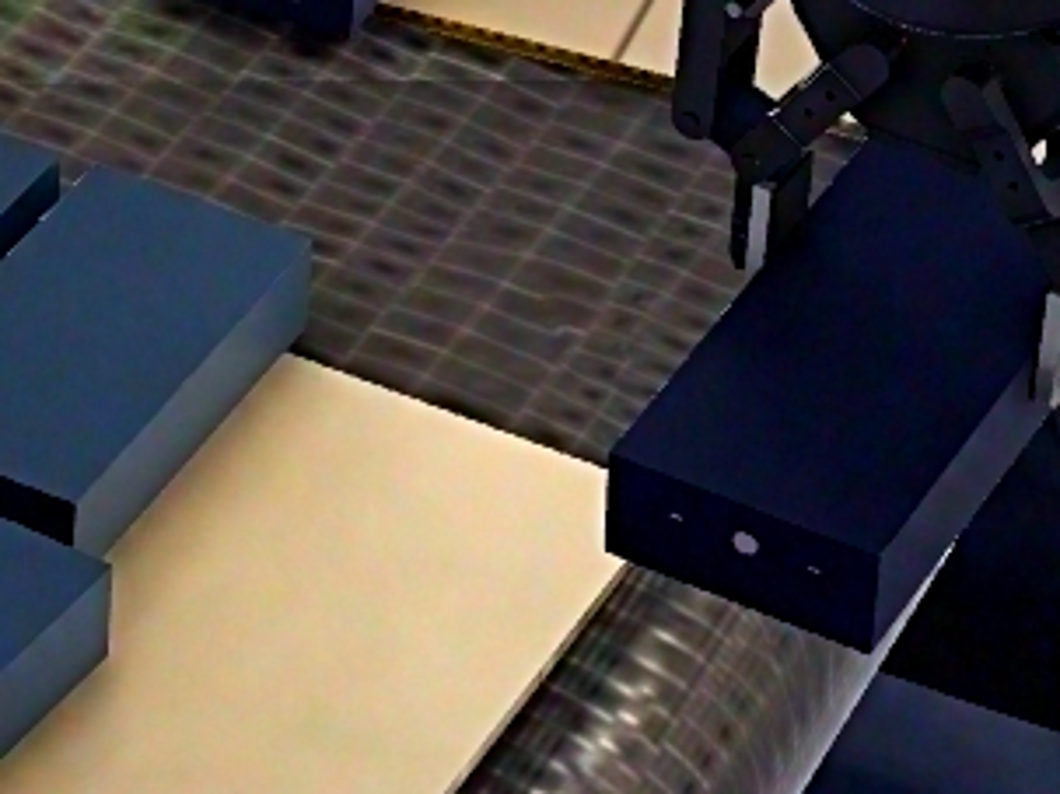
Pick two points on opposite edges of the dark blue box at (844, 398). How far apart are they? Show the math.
Physical size: about 8.4 cm
Endpoints: (724, 308), (982, 502)
Apparent size = sqrt((982 - 724)^2 + (502 - 308)^2) = 323 px
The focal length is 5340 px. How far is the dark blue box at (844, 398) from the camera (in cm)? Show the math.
Distance = focal length * physical size / apparent size = 5340 * 8.4 / 323 = 138.9 cm
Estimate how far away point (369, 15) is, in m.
1.819
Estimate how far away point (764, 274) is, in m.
1.392
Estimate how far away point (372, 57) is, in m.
1.800
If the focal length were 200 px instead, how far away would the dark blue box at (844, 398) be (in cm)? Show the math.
Distance = focal length * physical size / apparent size = 200 * 8.4 / 323 = 5.2 cm
